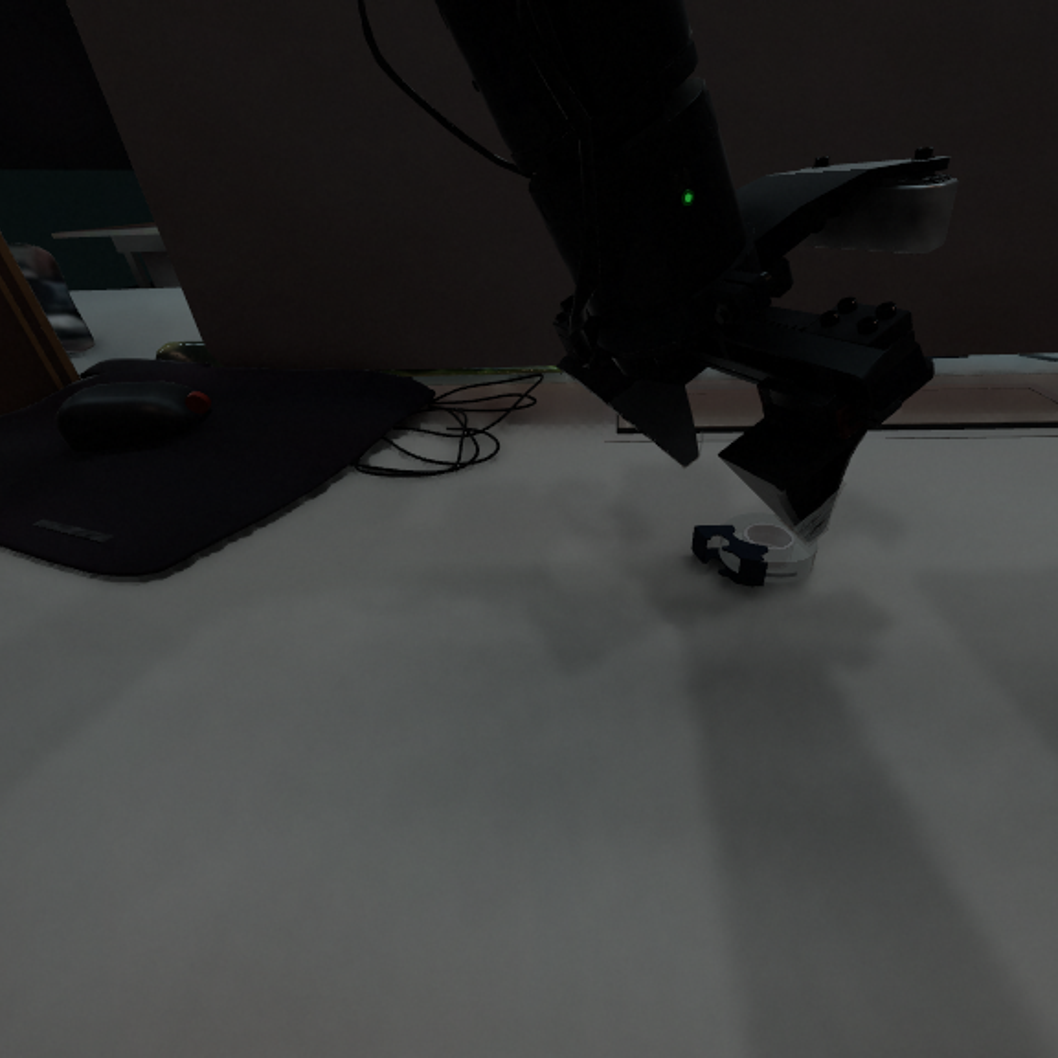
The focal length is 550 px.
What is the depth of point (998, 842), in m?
0.170
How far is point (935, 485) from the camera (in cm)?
35.7
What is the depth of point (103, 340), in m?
0.804
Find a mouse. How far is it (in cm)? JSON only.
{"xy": [87, 423], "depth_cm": 42.3}
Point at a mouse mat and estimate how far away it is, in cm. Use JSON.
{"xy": [265, 439], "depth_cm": 43.0}
